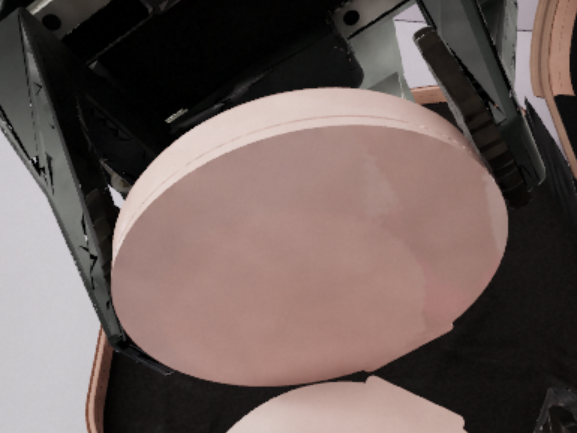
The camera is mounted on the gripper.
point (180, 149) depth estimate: 7.5 cm
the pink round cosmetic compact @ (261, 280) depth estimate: 8.8 cm
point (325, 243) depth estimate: 8.4 cm
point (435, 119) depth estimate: 7.9 cm
